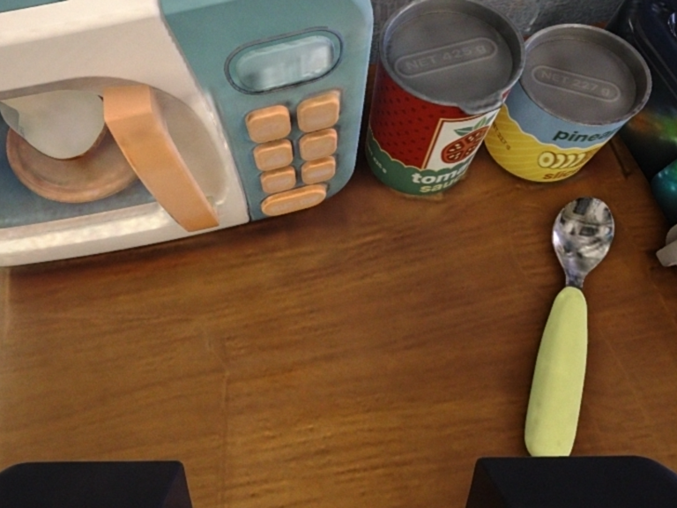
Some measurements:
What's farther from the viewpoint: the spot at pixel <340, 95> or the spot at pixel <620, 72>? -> The spot at pixel <620, 72>.
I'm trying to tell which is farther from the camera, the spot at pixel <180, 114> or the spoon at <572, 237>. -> The spoon at <572, 237>.
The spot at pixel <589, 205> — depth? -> 26.5 cm.
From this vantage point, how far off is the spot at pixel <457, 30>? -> 22.4 cm.
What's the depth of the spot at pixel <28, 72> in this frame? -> 12.9 cm.
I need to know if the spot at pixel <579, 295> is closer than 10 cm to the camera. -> No.
